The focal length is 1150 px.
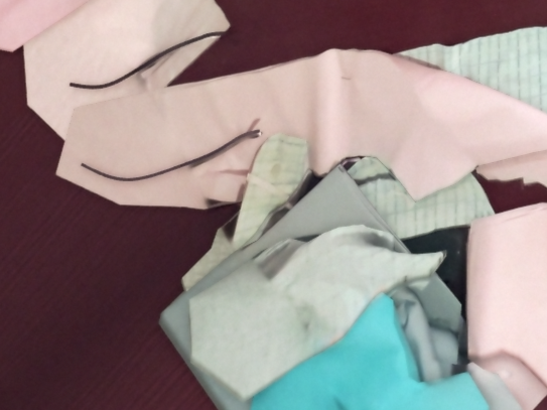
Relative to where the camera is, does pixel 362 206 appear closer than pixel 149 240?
Yes

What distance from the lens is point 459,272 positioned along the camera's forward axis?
120.6 cm

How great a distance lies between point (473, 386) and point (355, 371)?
0.402 feet

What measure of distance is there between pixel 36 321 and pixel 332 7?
1.686 ft

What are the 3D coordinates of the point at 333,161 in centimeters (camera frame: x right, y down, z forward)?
(6.7, -4.8, 127.1)

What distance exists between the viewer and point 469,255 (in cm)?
119.7

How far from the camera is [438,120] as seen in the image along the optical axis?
1242 millimetres

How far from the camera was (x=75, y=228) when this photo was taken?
1.389 m

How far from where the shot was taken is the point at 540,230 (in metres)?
1.170

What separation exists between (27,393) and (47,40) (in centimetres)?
44.2

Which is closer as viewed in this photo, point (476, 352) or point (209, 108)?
point (476, 352)

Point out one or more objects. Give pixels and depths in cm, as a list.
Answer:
- crumpled light grey cloth [322, 295]: 120.3 cm

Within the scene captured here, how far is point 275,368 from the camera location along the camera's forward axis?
1.213 meters

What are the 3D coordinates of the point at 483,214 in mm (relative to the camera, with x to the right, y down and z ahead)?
(220, 10, 1208)

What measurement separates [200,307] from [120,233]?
16.6cm

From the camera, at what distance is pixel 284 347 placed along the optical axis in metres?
1.211

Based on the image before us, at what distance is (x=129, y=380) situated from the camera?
4.336 ft

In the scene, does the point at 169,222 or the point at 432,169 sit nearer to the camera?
the point at 432,169
